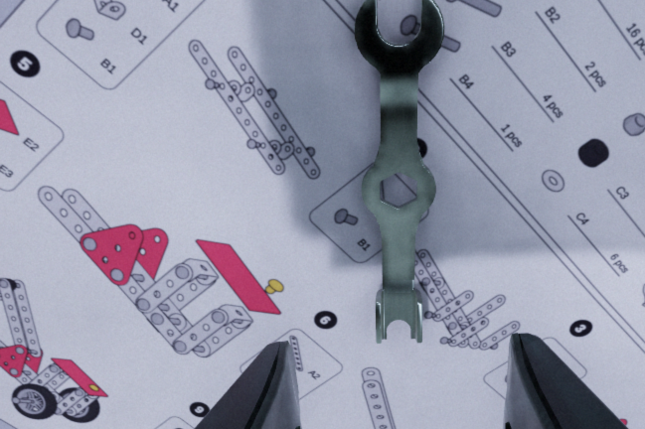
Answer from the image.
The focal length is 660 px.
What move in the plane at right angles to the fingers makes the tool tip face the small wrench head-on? The offset is 1 mm right and 32 mm up.
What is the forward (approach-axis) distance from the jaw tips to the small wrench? I'd say 31 mm.
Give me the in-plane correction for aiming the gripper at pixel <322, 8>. Slide 12 mm left and 46 mm up.
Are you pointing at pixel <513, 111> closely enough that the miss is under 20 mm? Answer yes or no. No
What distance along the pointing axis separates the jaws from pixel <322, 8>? Roughly 33 mm ahead of the tips.
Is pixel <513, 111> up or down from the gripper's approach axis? To aim directly at pixel <513, 111>, the end effector must shift, in its own frame, up.
